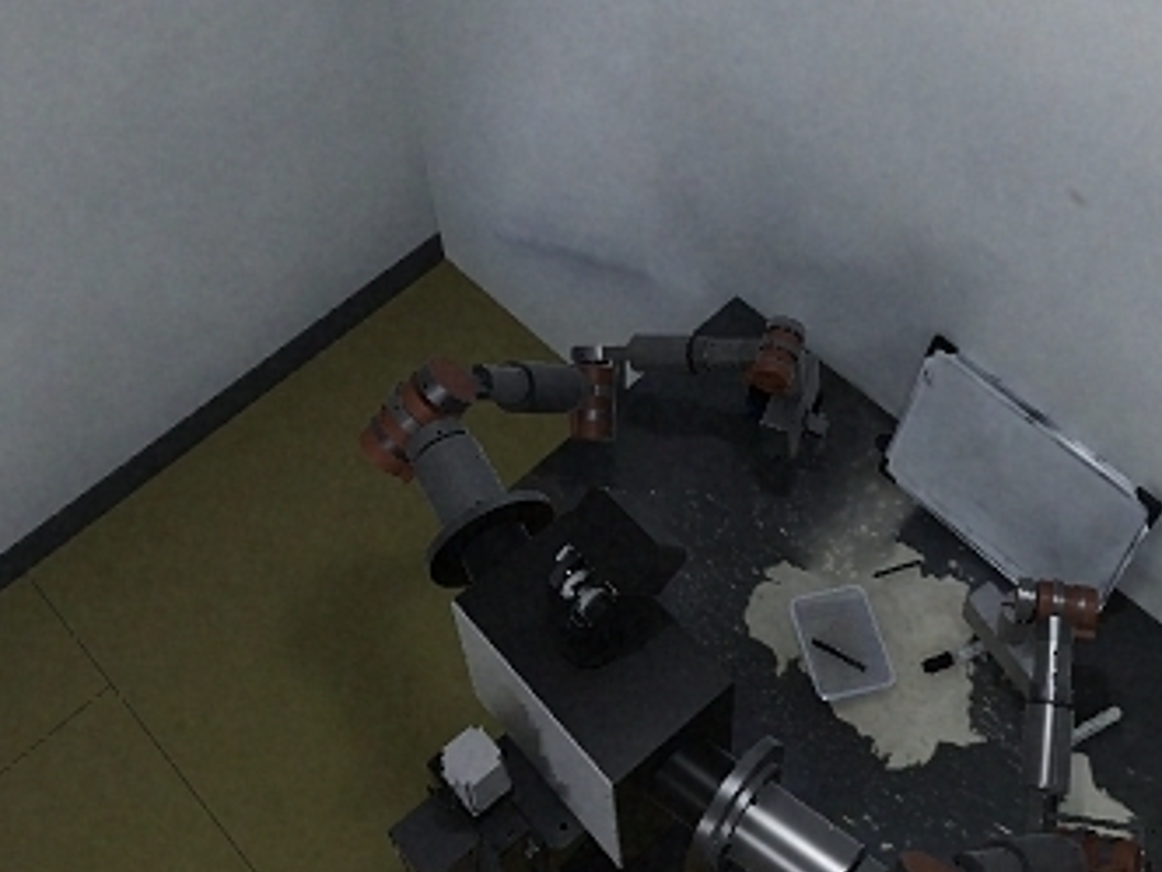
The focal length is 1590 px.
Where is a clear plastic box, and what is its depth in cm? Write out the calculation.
Position in the image: (831, 607)
Opposite edges: (825, 592), (859, 692)
Apparent size = sqrt((859 - 825)**2 + (692 - 592)**2) = 106 px
True size ~ 15.1 cm
Depth = focal length * true size / apparent size = 1590 * 15.1 / 106 = 226.5 cm
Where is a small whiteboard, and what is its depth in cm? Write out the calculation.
Position in the image: (1037, 527)
Opposite edges: (906, 405), (1125, 570)
Apparent size = sqrt((1125 - 906)**2 + (570 - 405)**2) = 274 px
True size ~ 39.5 cm
Depth = focal length * true size / apparent size = 1590 * 39.5 / 274 = 229.2 cm
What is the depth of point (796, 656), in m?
2.391
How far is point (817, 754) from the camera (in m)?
2.294
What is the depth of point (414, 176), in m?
3.630
